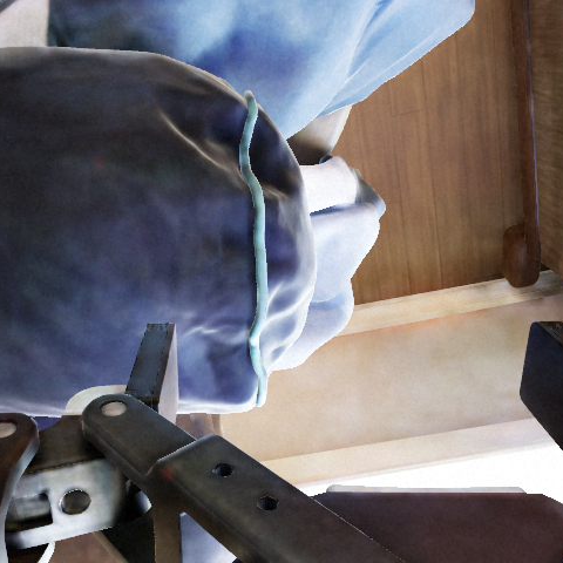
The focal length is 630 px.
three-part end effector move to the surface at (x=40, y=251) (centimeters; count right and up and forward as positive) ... [-9.7, +0.4, +5.8]
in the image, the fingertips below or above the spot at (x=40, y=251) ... below
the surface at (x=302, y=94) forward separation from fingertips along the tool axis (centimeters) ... 22.3
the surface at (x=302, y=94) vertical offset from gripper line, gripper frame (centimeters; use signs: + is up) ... +4.6
